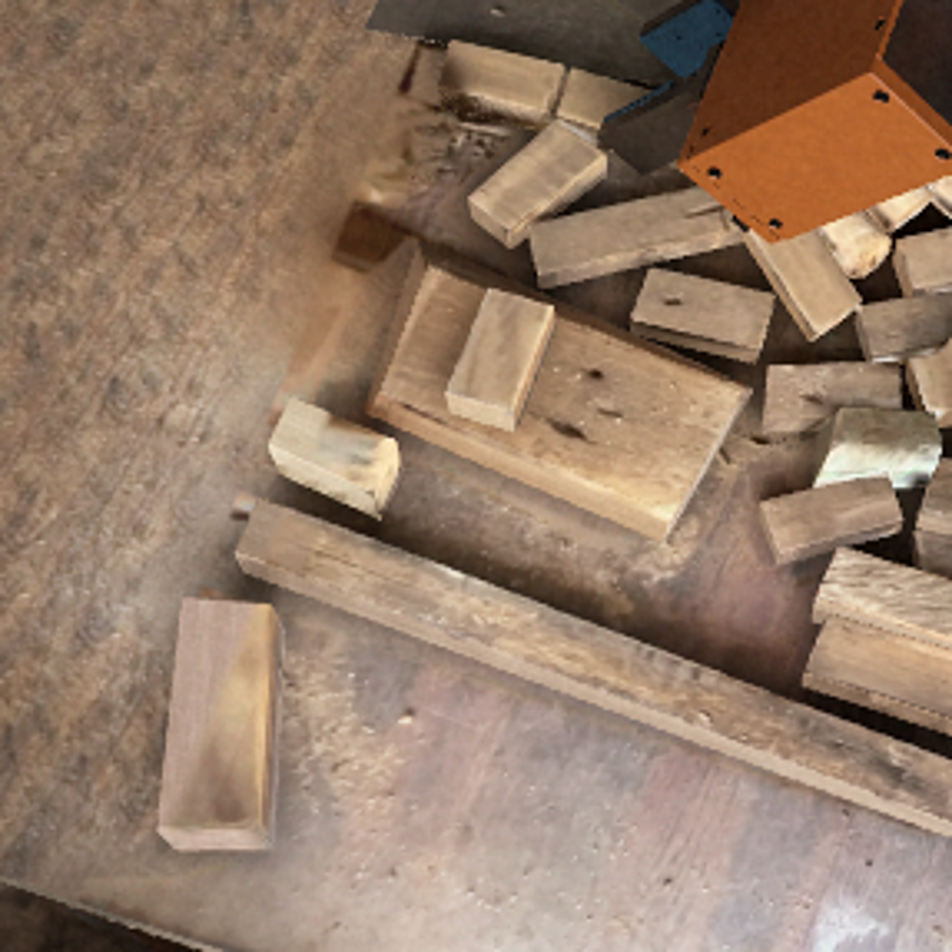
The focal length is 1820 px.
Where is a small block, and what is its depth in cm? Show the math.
Pixel: (313, 452)
Opposite edges: (275, 429), (397, 484)
Apparent size = √((397 − 275)² + (484 − 429)²) = 134 px
Real size ≈ 4.5 cm
Distance = focal length × real size / apparent size = 1820 × 4.5 / 134 = 61.1 cm
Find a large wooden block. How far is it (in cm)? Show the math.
Pixel: (608, 389)
Opposite edges: (391, 325), (709, 466)
Apparent size = √((709 − 391)² + (466 − 325)²) = 348 px
Real size ≈ 12.3 cm
Distance = focal length × real size / apparent size = 1820 × 12.3 / 348 = 64.3 cm
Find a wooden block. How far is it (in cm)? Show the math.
Pixel: (243, 658)
Opposite edges: (214, 848), (228, 600)
Apparent size = √((228 − 214)² + (848 − 600)²) = 248 px
Real size ≈ 8.1 cm
Distance = focal length × real size / apparent size = 1820 × 8.1 / 248 = 59.4 cm
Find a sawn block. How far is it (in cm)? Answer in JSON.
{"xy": [950, 602], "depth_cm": 59.6}
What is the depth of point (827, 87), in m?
0.512
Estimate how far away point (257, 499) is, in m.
0.617
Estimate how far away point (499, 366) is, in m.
0.616
